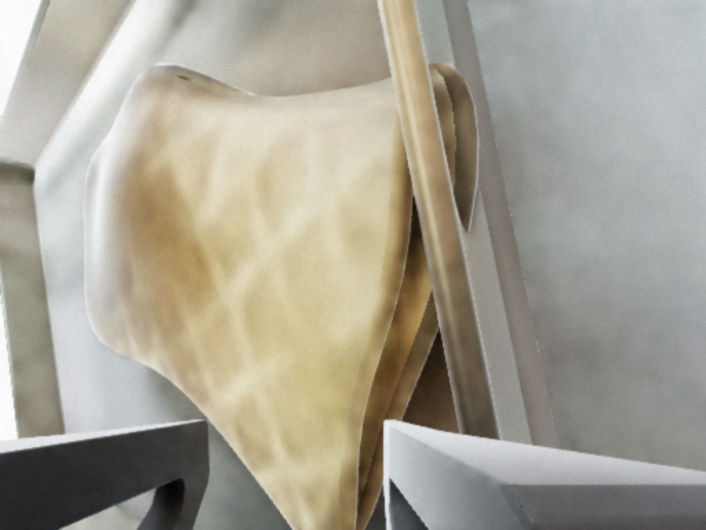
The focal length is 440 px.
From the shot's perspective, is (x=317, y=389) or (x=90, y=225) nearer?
(x=317, y=389)

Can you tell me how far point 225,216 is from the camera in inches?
6.39

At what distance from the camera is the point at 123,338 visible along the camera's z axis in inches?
9.30

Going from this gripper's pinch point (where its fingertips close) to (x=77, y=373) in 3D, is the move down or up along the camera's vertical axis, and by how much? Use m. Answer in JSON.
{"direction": "down", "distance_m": 0.070}

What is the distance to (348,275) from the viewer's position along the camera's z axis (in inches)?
4.83

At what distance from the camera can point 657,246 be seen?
23.5 cm

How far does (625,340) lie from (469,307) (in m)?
0.21

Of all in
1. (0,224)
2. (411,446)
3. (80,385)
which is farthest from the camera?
(0,224)

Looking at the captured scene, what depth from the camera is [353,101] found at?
130 millimetres

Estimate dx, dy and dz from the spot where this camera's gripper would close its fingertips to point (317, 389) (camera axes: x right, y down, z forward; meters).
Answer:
(0.002, -0.003, 0.038)

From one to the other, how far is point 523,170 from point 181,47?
217 millimetres

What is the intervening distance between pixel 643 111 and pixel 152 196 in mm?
248

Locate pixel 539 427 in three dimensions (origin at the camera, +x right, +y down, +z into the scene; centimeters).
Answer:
(7.0, 6.1, 16.6)

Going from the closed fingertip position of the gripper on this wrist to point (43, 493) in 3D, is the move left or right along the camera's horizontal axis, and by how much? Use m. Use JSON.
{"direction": "left", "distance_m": 0.022}

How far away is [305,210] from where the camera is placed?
13.4 cm

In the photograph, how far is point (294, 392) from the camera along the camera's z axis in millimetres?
148

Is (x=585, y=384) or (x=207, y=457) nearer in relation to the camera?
(x=207, y=457)

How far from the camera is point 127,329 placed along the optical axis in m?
0.23

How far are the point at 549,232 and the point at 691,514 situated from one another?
0.883 ft

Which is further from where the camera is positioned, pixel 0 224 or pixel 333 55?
pixel 0 224

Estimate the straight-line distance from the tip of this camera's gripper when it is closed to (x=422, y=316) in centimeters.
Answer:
4.7

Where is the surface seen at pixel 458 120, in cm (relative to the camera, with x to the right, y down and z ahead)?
(2.5, -3.4, 10.5)

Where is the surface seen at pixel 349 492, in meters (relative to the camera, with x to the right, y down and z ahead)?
(-0.001, 0.071, 0.139)

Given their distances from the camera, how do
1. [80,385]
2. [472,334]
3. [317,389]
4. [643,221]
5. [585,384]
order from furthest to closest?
[80,385], [585,384], [643,221], [317,389], [472,334]

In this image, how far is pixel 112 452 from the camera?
0.06m

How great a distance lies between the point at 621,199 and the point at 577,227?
27 millimetres

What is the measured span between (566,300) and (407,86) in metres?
0.22
